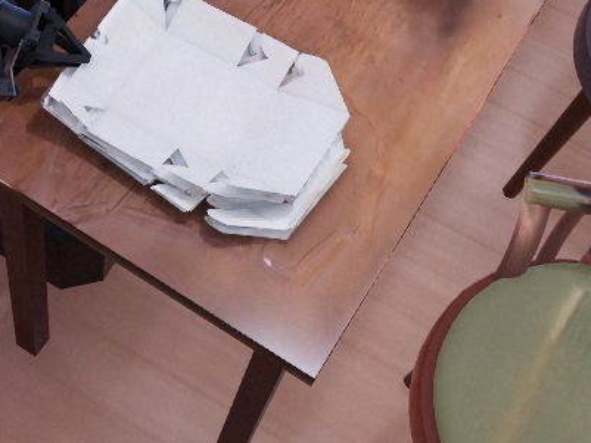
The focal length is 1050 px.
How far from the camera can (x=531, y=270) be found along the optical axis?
1761 millimetres

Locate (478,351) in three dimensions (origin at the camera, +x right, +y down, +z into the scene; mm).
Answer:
(280, 199, 1666)

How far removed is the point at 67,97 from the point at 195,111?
183 mm

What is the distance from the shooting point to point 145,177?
1.398 metres

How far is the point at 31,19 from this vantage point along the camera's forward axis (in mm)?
1363

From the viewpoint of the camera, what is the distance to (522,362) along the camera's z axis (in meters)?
1.667

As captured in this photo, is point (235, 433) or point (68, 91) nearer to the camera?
point (68, 91)

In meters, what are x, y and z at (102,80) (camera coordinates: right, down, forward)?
(-0.270, -0.198, 1.448)

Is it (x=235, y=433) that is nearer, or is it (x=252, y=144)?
(x=252, y=144)

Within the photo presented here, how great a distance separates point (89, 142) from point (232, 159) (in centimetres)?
19.8

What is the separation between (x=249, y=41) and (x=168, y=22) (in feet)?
0.415

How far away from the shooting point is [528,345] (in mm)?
1683

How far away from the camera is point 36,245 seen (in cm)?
168.2

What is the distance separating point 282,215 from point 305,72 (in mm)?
215

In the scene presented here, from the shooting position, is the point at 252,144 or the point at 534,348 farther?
the point at 534,348

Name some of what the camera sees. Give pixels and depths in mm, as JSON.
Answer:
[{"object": "chair", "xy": [541, 437], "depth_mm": 1613}]

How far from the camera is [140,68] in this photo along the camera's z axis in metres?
1.483

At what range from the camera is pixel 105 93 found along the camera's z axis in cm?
144.8
